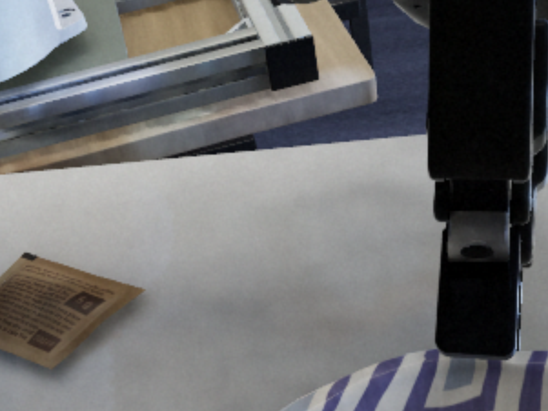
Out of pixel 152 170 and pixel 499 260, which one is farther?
pixel 152 170

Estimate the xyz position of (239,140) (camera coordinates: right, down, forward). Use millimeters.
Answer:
(-64, -118, 1909)

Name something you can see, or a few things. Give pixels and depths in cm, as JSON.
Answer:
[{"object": "brown packet", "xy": [40, 302], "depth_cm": 41.2}]

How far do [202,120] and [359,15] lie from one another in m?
0.278

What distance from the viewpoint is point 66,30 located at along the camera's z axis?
81.2 cm

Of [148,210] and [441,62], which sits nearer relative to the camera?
[441,62]

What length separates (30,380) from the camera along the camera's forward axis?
38.5 cm

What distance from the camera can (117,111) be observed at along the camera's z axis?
793 mm

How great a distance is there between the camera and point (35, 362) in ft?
1.273

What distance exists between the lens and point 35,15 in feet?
2.578

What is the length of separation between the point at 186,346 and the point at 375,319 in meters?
0.071

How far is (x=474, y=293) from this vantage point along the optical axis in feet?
0.982

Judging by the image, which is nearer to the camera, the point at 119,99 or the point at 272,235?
the point at 272,235

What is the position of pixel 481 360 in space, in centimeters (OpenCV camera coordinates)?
(6.1, 4.6, 31.2)

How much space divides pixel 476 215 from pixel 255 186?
0.616 feet

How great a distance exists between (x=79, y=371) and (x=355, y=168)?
6.29 inches

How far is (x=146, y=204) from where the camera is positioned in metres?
0.471

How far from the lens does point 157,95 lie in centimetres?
80.3
